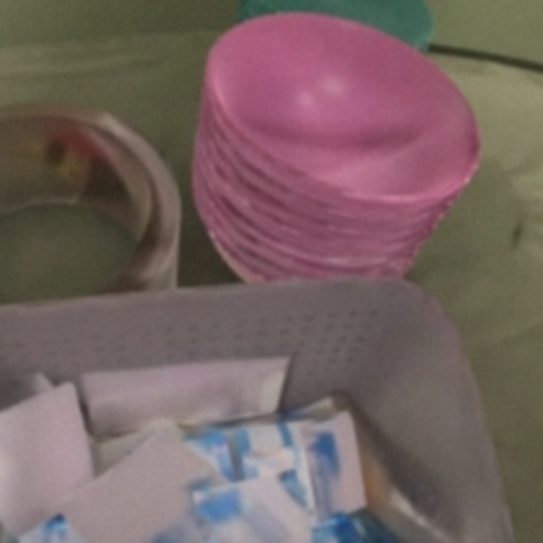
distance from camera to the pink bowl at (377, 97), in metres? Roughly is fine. 0.19 metres
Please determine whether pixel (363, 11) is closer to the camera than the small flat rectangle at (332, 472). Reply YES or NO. NO
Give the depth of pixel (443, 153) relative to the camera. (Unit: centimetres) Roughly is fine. 17 centimetres
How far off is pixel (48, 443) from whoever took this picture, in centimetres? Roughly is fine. 13 centimetres
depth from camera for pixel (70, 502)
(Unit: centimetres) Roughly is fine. 14 centimetres
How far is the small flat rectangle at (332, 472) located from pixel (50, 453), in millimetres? 83 millimetres
